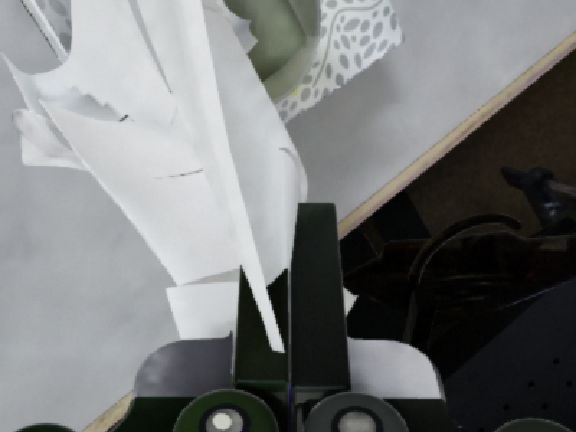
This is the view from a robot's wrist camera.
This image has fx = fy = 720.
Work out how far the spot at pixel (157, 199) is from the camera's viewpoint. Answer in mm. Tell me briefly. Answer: 166 mm or so.
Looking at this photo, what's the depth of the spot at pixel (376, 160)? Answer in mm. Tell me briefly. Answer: About 428 mm from the camera.
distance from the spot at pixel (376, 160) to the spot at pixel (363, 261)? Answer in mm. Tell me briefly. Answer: Looks like 625 mm.
